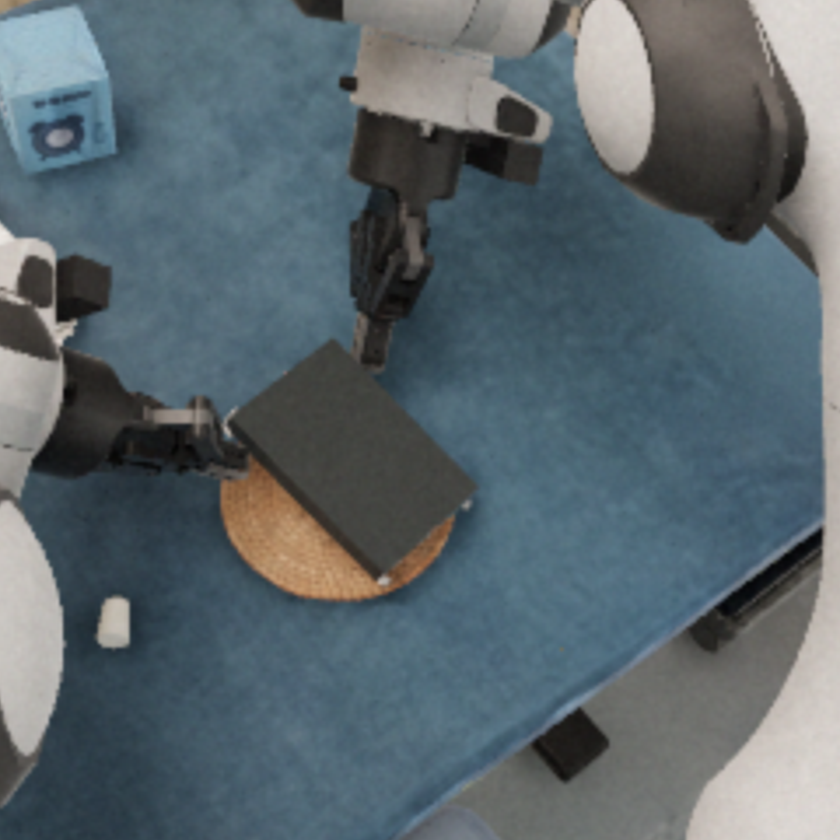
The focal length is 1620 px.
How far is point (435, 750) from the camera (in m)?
1.029
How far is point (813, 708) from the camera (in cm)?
63.7
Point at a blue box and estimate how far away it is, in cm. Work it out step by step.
Pixel: (68, 106)
Opposite edges: (35, 14), (69, 164)
Apparent span = √((69 − 35)² + (164 − 14)²) = 154 px
Actual span ≈ 10.7 cm
Depth = focal length × actual span / apparent span = 1620 × 10.7 / 154 = 112.6 cm
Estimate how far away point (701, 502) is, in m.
1.162
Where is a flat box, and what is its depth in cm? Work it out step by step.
Pixel: (369, 502)
Opposite edges: (274, 381), (428, 535)
Apparent span = √((428 − 274)² + (535 − 381)²) = 218 px
Actual span ≈ 14.4 cm
Depth = focal length × actual span / apparent span = 1620 × 14.4 / 218 = 107.0 cm
